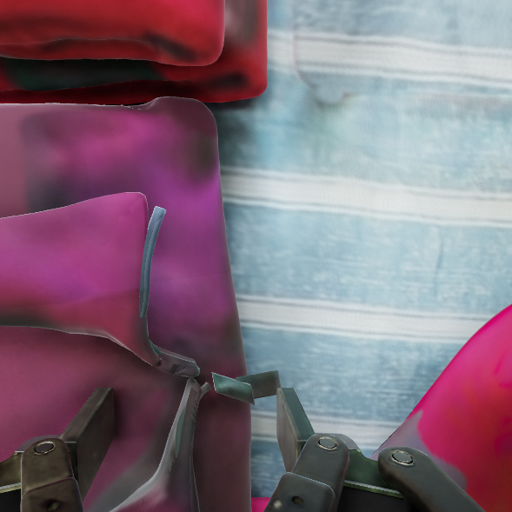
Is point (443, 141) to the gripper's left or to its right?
Right
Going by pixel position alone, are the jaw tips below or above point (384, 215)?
Below
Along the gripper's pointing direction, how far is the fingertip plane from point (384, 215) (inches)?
2.9 in
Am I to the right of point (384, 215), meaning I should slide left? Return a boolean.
False
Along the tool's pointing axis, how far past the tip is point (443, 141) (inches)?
2.9 in
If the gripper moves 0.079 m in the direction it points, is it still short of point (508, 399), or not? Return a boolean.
False
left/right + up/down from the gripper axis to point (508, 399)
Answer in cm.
16.4 cm right, 1.8 cm down
